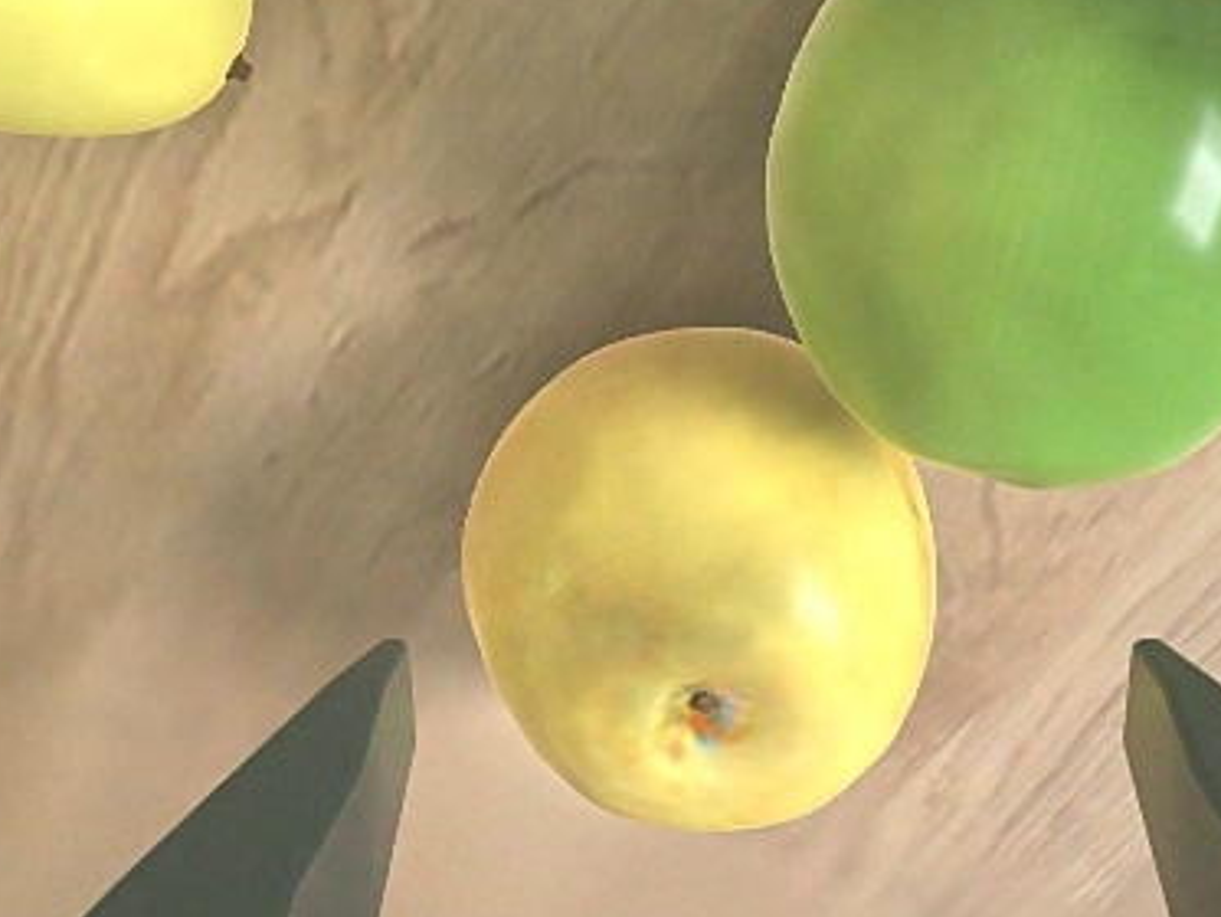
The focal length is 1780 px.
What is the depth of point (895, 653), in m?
0.26
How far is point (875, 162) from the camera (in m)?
0.22
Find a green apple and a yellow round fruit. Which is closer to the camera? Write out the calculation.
Green apple: pixel (1137, 171), depth ≈ 21.0 cm
Yellow round fruit: pixel (751, 597), depth ≈ 24.8 cm
Depths: 21.0 < 24.8
Answer: green apple
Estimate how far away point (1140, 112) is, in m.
0.21
